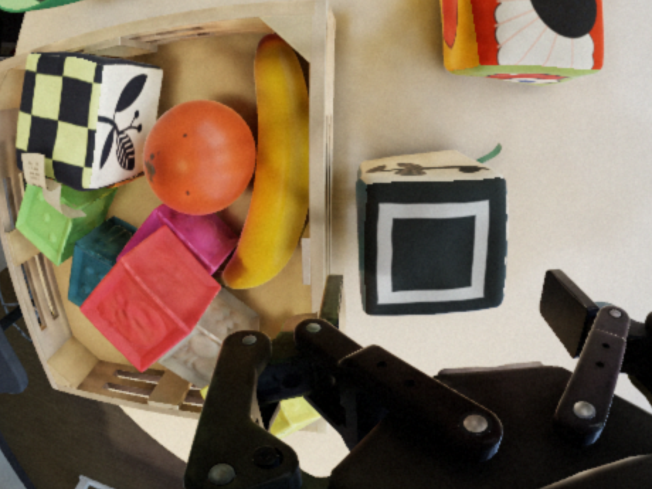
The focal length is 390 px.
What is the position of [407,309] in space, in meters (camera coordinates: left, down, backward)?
(-0.044, 0.036, -0.207)

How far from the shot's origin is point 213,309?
26.8 centimetres

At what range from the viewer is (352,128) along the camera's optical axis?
0.838 feet

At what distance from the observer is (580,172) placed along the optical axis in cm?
24.7

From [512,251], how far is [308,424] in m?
0.20

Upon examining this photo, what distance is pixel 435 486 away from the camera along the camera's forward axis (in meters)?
0.06

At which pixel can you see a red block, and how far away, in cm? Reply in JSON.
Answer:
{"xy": [150, 281], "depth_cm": 19.5}

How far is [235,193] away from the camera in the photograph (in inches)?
8.90

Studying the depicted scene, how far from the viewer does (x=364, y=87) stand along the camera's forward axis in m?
0.24

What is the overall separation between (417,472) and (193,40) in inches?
10.91

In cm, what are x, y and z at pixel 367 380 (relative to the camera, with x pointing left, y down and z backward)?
(-0.9, 3.1, -8.4)

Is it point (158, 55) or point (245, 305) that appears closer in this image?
point (158, 55)

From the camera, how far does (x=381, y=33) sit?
0.23 meters

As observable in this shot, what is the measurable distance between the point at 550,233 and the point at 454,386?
233 millimetres

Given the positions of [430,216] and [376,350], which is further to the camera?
[430,216]

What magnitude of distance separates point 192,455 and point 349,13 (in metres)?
0.26

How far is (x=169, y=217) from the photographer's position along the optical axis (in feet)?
0.78

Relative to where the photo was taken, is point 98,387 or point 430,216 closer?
point 430,216
